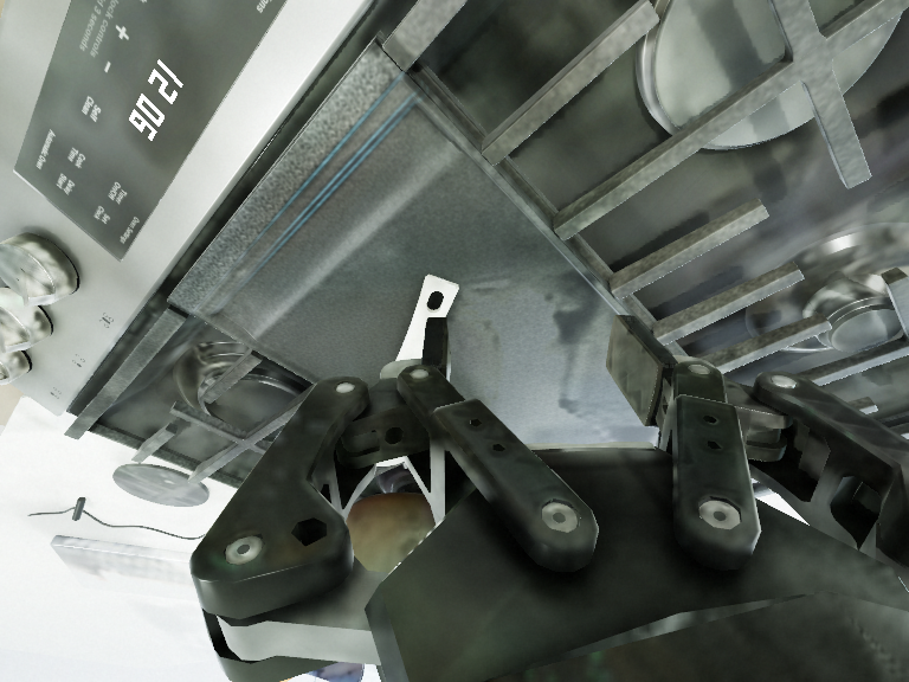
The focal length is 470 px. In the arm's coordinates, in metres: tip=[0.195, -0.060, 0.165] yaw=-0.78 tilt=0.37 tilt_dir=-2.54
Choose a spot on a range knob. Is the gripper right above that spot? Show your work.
Range knob: pixel (24, 256)
Where the gripper would land: (512, 174)
Gap right in the picture ≈ -0.323 m
Gap up in the picture ≈ -0.075 m
Picture right, in the arm's axes = (cos(yaw), sin(yaw)) = (cos(-0.78), sin(-0.78)) = (0.711, -0.703)
Picture up, in the arm's axes = (-sin(yaw), cos(yaw)) = (0.703, 0.711)
Move = gap right × picture right + gap up × picture up = -0.323 × (0.711, -0.703) + (-0.075) × (0.703, 0.711) = (-0.282, 0.174) m
New position = tip + move = (0.195, -0.060) + (-0.282, 0.174) = (-0.087, 0.114) m
Distance to move = √((-0.282)² + 0.174²) = 0.331 m
Lined up (within 0.02 m)? 0.331 ≥ 0.02, so no
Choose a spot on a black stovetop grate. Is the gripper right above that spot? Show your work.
Black stovetop grate: pixel (423, 19)
Where the gripper would land: (512, 174)
Gap right in the picture ≈ -0.045 m
Gap up in the picture ≈ 0.072 m
Picture right, in the arm's axes = (cos(yaw), sin(yaw)) = (cos(-0.78), sin(-0.78)) = (0.711, -0.703)
Picture up, in the arm's axes = (-sin(yaw), cos(yaw)) = (0.703, 0.711)
Move = gap right × picture right + gap up × picture up = -0.045 × (0.711, -0.703) + 0.072 × (0.703, 0.711) = (0.019, 0.083) m
New position = tip + move = (0.195, -0.060) + (0.019, 0.083) = (0.214, 0.023) m
Distance to move = √(0.019² + 0.083²) = 0.085 m
Lined up (within 0.02 m)? 0.085 ≥ 0.02, so no
